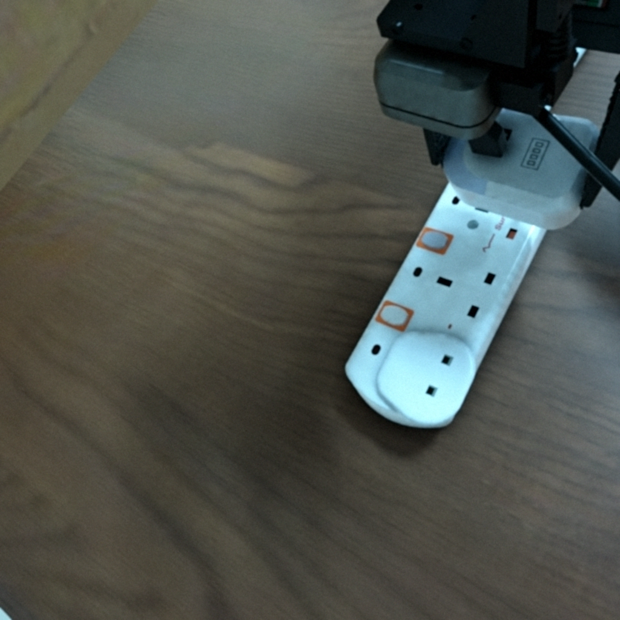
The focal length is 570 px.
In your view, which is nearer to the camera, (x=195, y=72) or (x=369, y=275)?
(x=369, y=275)

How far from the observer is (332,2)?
507 millimetres

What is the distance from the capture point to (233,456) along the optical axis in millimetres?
350

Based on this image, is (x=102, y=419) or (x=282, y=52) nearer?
(x=102, y=419)

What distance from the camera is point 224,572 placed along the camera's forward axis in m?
0.32

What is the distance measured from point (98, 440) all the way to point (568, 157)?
0.33 m

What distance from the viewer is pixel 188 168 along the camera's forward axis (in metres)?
0.47

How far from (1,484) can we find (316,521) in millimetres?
224

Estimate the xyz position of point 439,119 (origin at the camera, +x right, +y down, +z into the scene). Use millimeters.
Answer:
(43, -63, 189)

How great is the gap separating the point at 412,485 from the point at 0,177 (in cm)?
45.0

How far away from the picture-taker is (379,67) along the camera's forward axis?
0.618 ft

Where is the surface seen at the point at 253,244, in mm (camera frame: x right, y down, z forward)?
(-41, -48, 416)

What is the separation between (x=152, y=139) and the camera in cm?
49.6

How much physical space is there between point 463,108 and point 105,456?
31.1 centimetres

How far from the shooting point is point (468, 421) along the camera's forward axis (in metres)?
0.32

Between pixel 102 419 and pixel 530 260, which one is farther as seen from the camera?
pixel 102 419

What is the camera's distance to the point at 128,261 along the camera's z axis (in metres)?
0.44

